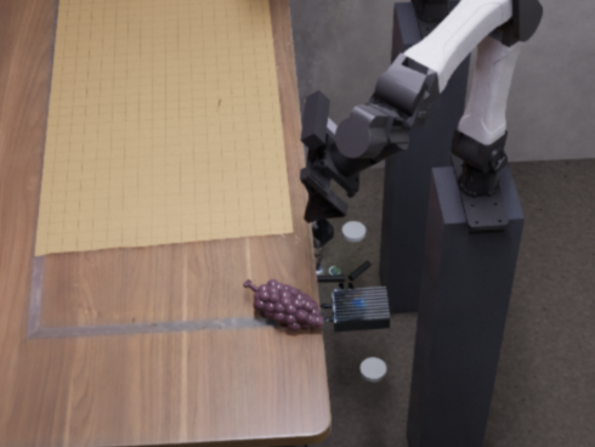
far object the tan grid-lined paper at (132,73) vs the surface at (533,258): The surface at (533,258).
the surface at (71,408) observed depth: 1.78 metres.
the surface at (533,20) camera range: 1.80 metres.
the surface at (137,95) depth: 2.28 metres.
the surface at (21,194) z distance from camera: 2.10 metres.
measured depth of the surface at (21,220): 2.06 metres.
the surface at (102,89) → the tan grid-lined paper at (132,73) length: 0.07 metres.
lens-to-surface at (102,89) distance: 2.29 metres.
